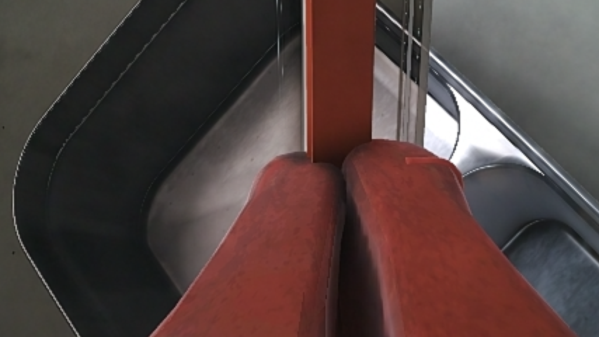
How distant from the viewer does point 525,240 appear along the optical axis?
337 millimetres

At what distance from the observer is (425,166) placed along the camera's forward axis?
0.283 ft

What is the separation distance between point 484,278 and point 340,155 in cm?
2.7

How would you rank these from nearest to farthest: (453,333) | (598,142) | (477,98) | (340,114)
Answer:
(453,333)
(340,114)
(477,98)
(598,142)

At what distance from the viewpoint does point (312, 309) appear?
0.07m

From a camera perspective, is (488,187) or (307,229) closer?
(307,229)

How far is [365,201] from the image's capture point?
0.269ft

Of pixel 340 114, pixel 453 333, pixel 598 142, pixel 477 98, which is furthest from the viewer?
pixel 598 142

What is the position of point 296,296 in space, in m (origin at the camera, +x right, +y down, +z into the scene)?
(0.000, 0.009, 0.069)

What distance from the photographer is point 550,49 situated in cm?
35.2

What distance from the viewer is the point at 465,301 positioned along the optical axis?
6.5 centimetres

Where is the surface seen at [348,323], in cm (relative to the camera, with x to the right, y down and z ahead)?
(0.4, 1.4, 8.8)

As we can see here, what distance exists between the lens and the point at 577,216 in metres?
0.29

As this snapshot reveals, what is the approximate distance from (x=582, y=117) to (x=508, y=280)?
28.6 centimetres

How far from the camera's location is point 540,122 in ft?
1.14

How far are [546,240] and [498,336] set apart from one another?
282 millimetres

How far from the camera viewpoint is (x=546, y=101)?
13.71 inches

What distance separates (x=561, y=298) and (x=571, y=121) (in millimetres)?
61

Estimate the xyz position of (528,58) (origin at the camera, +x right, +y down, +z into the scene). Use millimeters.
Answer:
(81, -39, 356)

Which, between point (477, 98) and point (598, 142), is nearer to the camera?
point (477, 98)

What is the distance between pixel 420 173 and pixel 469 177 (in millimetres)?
220

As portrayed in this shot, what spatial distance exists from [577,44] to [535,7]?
0.85 inches
